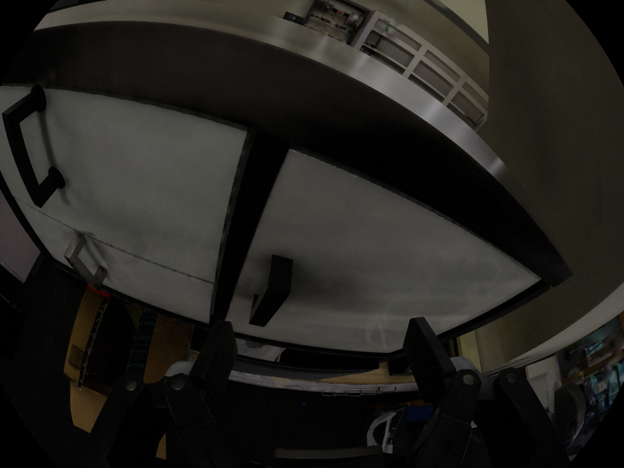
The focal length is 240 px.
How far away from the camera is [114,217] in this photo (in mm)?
148

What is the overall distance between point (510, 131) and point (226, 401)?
1.989 m

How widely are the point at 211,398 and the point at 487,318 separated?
13.96 inches

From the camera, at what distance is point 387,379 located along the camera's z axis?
2.625 ft

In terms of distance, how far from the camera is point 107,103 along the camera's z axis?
7.8cm

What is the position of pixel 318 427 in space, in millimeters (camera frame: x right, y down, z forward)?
(44, 1328, 1255)

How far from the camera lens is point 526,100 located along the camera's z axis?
464mm

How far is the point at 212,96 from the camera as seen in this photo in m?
0.078

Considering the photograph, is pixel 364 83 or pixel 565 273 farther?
pixel 565 273

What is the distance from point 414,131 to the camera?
0.086 m

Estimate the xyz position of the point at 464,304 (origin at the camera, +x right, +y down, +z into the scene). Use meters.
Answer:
(0.185, 0.086, 0.238)

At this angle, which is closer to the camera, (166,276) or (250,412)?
(166,276)

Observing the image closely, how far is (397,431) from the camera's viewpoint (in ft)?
3.583

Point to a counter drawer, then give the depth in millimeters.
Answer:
[389,385], 827 millimeters

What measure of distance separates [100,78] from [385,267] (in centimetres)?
21.6

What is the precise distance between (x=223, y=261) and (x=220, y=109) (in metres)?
0.124

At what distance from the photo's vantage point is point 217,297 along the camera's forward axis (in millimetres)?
236

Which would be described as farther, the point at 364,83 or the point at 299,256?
the point at 299,256
